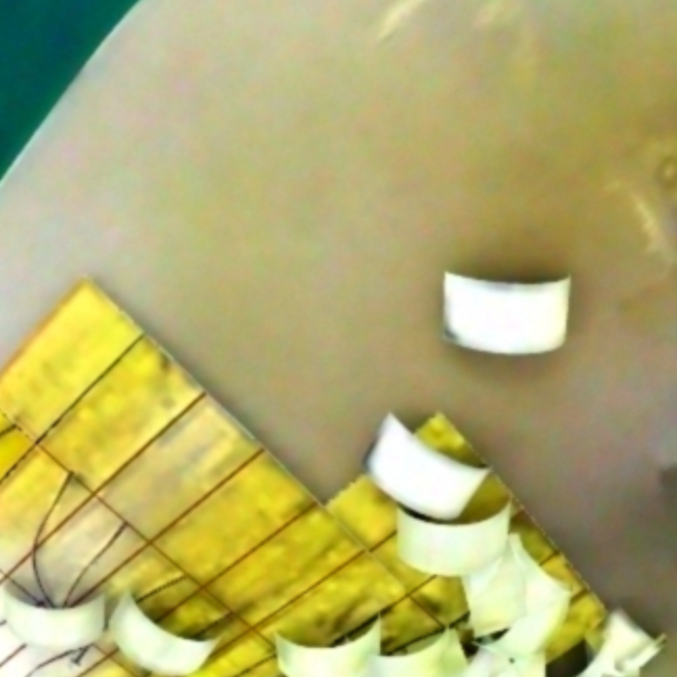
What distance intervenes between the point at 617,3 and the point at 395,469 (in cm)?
14.5

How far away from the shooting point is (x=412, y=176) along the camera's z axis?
17.1cm

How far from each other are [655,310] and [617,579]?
10.0 centimetres

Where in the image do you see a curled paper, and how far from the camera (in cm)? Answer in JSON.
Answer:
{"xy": [32, 621], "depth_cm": 18.3}

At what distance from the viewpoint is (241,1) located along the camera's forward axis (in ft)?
0.501

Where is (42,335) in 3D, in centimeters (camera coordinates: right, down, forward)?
(-8.0, -0.3, 17.2)

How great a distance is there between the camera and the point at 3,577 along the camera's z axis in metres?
0.194

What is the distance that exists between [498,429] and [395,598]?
6.5cm

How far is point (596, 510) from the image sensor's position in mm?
210

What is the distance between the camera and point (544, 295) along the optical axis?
17.0 cm

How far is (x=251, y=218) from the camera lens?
0.171 metres

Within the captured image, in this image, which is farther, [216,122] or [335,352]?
[335,352]

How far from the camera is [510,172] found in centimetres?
17.3

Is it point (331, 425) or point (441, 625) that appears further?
point (441, 625)

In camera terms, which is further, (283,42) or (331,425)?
(331,425)

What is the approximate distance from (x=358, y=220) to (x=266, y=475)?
77 mm

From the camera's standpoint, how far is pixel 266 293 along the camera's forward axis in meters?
0.178

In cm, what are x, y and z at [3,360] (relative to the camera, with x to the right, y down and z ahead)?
(-9.5, 0.4, 17.5)
